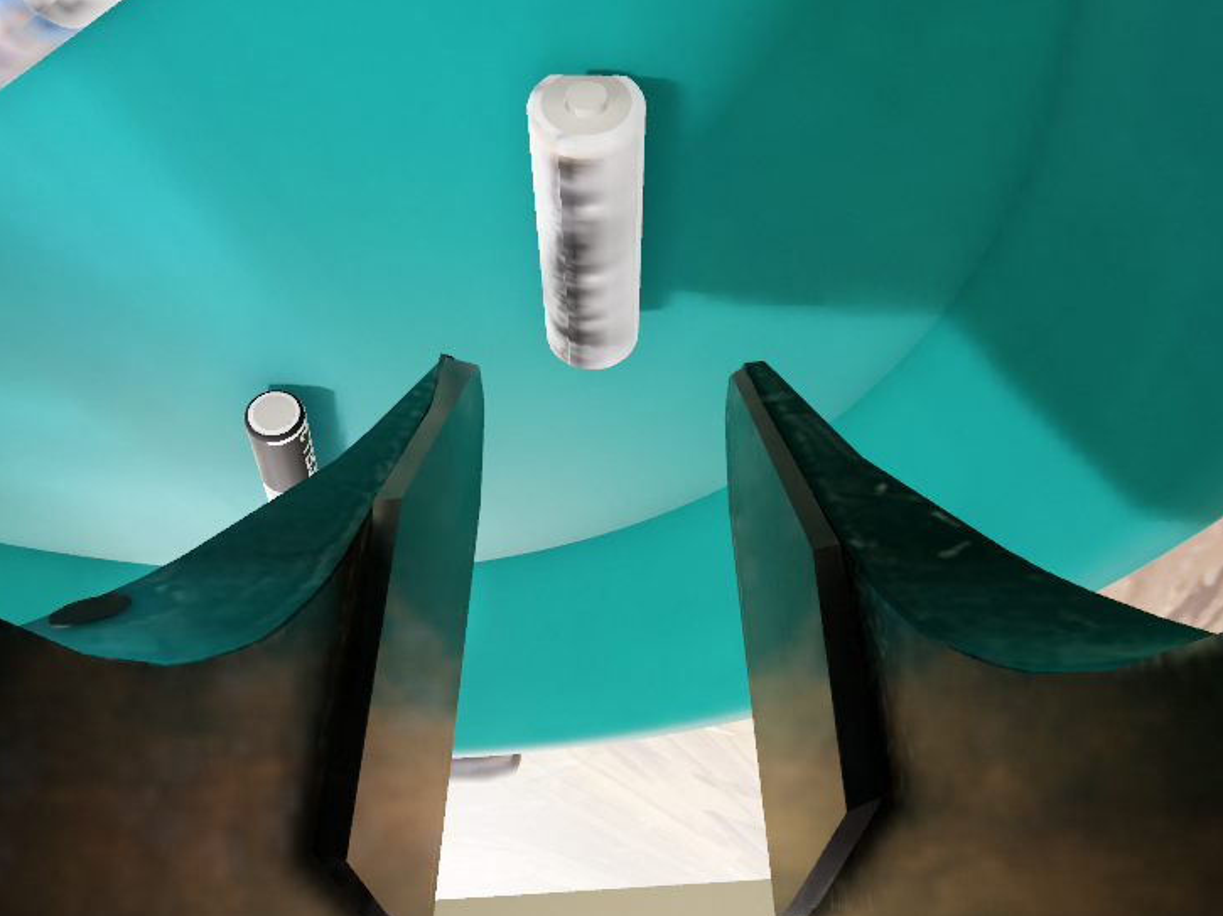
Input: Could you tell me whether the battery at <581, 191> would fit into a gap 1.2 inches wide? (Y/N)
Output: Y
